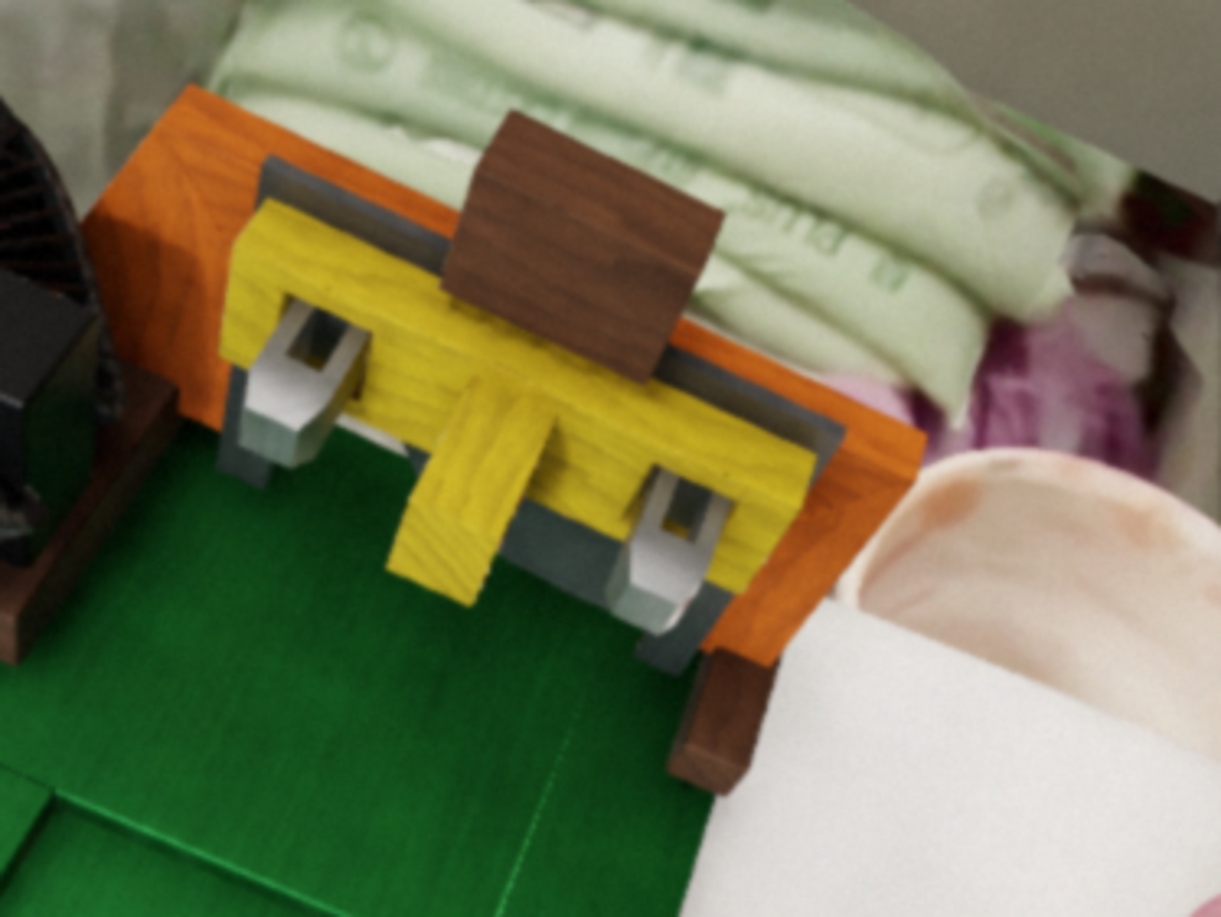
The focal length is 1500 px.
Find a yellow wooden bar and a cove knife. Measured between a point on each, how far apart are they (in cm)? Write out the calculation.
Yellow wooden bar: at (533, 399), depth ≈ 22.4 cm
Cove knife: at (566, 223), depth ≈ 20.5 cm
Difference across the image ≈ 2.2 cm
Depth difference = 22.4 - 20.5 = 1.9 cm
Distance = √(difference across the image² + depth difference²) = √(2.2² + 1.9²) = 2.9 cm
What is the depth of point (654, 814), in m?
0.277
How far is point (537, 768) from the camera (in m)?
0.274
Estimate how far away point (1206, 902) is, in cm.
32.1
